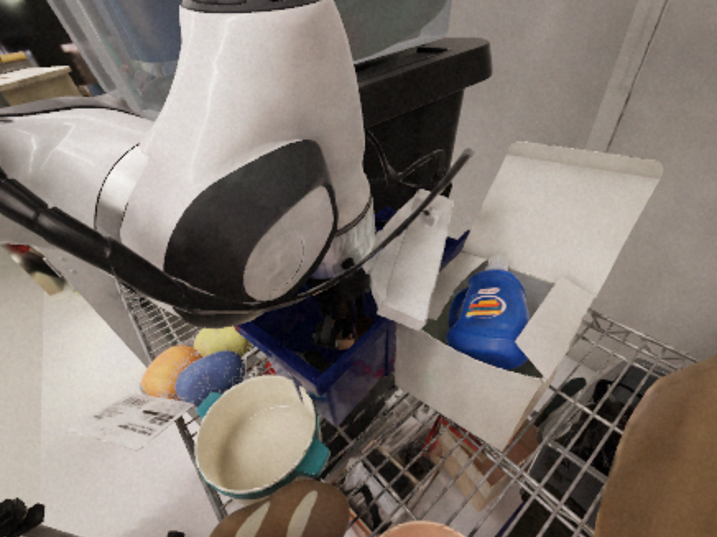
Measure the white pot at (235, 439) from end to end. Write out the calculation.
Actual span ≈ 13.4 cm
Opposite edges: (195, 461), (317, 416)
Span in pixels = √((317 - 195)² + (461 - 416)²) = 130 px
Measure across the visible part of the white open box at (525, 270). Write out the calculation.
Actual span ≈ 30.8 cm
Opposite edges: (437, 410), (600, 152)
Span in pixels = √((600 - 437)² + (410 - 152)²) = 305 px
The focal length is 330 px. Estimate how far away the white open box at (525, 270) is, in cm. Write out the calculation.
Distance = focal length · actual span / span in pixels = 330 · 30.8 / 305 = 33.3 cm
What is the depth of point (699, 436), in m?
0.27
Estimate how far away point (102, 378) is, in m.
1.43
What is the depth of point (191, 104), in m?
0.14
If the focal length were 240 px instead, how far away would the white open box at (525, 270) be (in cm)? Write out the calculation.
Distance = focal length · actual span / span in pixels = 240 · 30.8 / 305 = 24.2 cm
